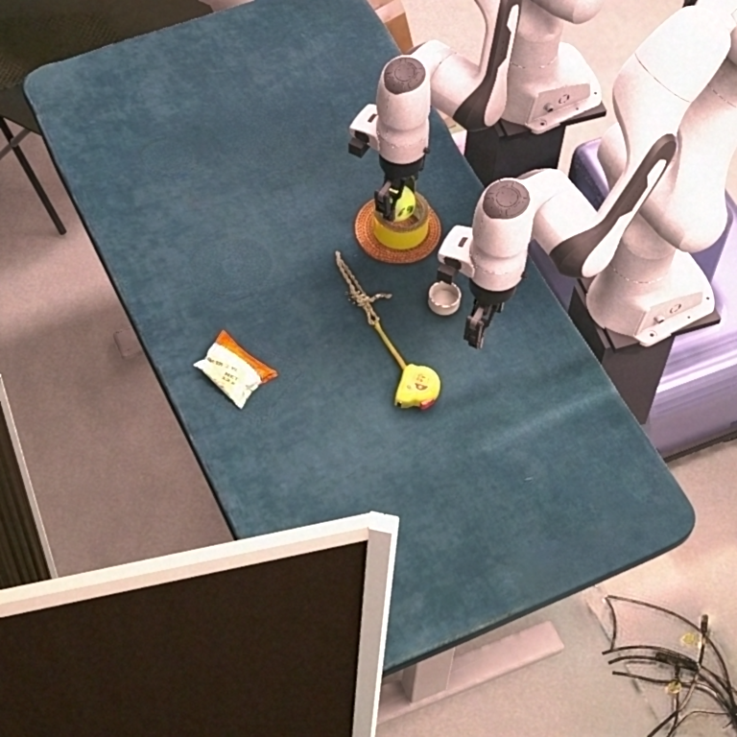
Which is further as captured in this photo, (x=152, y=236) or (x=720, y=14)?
(x=152, y=236)

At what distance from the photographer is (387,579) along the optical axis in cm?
170.8

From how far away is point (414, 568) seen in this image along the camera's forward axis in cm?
269.6

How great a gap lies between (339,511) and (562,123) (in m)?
0.92

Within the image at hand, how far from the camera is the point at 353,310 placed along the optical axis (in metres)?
2.96

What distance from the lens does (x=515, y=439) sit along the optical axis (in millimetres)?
2830

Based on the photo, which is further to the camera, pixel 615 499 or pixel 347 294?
pixel 347 294

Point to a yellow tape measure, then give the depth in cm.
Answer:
(420, 394), 283.0 cm

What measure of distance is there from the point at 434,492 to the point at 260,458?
0.960 ft

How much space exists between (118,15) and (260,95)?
0.69m

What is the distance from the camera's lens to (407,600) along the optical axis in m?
2.67

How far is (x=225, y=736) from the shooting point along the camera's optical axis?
201.0 cm

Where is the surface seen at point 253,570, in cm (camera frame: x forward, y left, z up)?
(165.0, 11.2, -19.7)

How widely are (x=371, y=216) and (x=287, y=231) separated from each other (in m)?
0.16

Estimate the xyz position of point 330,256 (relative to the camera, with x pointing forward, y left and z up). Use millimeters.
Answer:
(3018, 68, 200)

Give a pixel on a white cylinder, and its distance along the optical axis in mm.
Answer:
[446, 303], 2969 mm

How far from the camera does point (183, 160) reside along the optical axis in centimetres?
312.3

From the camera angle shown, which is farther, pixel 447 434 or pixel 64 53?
pixel 64 53

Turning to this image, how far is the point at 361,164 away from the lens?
313.3 cm

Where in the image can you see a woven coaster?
(363,225)
